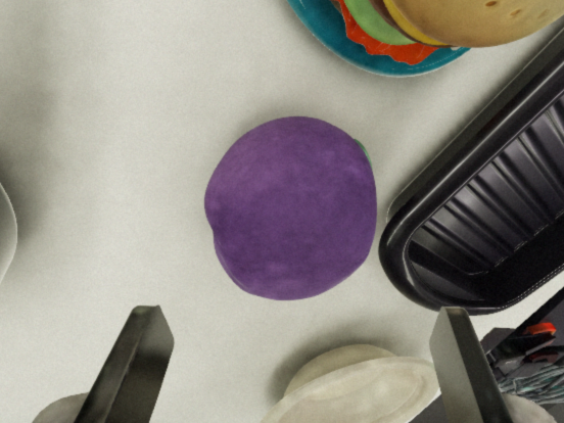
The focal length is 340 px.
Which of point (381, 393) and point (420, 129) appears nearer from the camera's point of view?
point (420, 129)

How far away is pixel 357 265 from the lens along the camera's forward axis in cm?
13.1

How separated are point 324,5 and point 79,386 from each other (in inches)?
10.44

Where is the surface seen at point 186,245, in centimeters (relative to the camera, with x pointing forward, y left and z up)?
(18.2, 4.9, -1.8)

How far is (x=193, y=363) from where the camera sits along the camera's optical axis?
0.244 m

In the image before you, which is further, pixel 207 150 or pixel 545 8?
pixel 207 150

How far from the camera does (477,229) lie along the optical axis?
0.211 m

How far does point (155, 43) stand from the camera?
5.04 inches

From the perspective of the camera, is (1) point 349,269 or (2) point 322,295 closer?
(1) point 349,269

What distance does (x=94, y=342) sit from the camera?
212 millimetres

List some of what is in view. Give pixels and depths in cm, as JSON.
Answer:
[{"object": "cream bowl", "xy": [357, 407], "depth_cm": 31.9}]

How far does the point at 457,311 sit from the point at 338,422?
28.2cm

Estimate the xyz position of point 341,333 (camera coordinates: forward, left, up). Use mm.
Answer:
(259, -48, -97)

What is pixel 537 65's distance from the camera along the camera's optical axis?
14.6 cm

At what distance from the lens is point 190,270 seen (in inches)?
7.57

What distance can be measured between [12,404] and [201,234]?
181 millimetres

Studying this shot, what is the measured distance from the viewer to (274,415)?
0.768 ft

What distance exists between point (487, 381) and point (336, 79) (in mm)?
122
